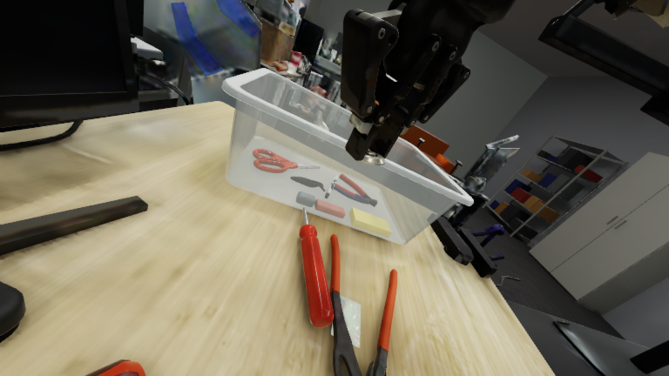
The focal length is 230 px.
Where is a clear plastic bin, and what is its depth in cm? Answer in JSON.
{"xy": [286, 156], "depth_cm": 30.1}
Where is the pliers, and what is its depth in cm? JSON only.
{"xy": [343, 337], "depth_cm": 21.2}
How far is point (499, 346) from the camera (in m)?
0.322
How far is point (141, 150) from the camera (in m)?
0.307
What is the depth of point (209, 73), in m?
0.737
